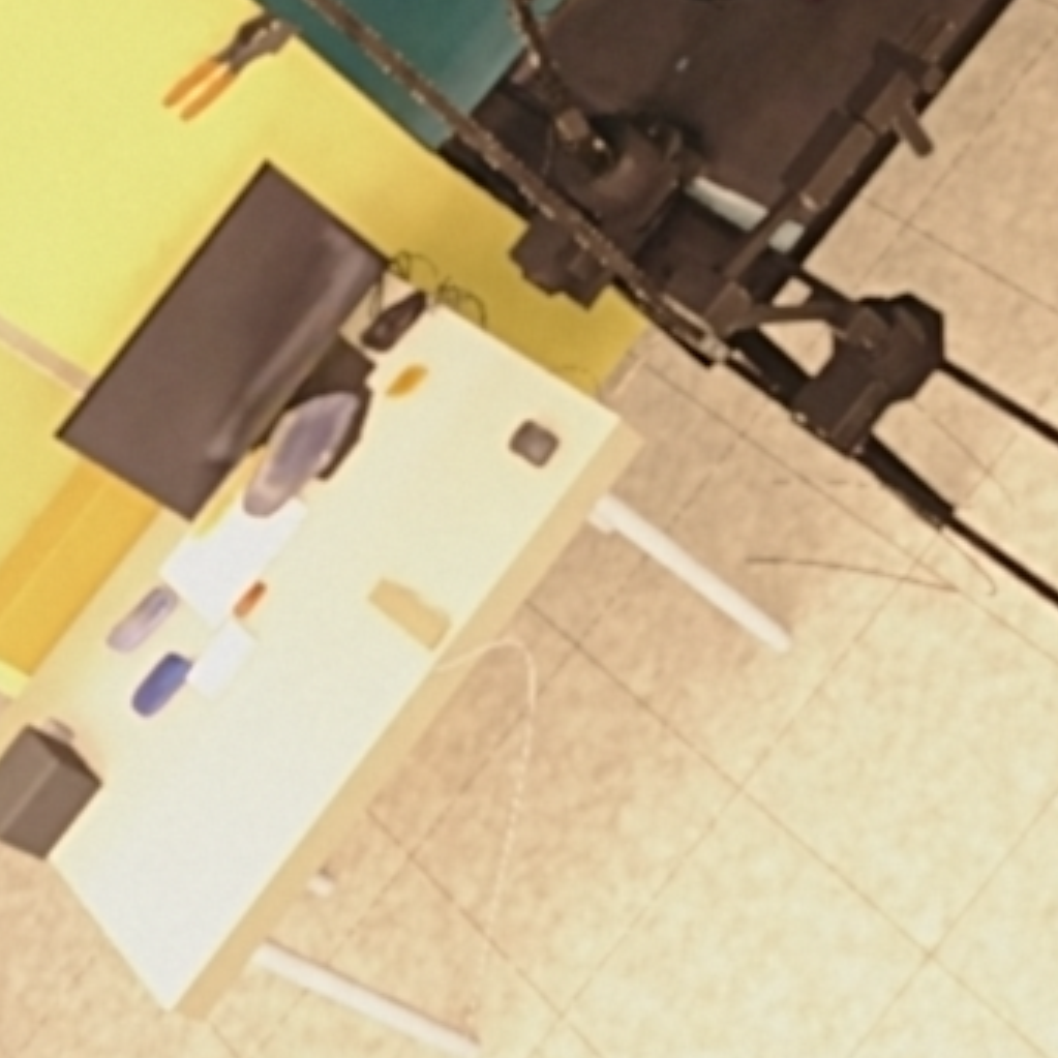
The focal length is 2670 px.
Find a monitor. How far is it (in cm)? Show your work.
Pixel: (274, 265)
Edge pixels: (142, 494), (350, 224)
Apparent size = √((350 − 142)² + (494 − 224)²) = 341 px
Real size ≈ 49.8 cm
Distance = focal length × real size / apparent size = 2670 × 49.8 / 341 = 389.9 cm
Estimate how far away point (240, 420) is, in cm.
395.2
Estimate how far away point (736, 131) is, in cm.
375.9
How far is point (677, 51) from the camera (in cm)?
390.2
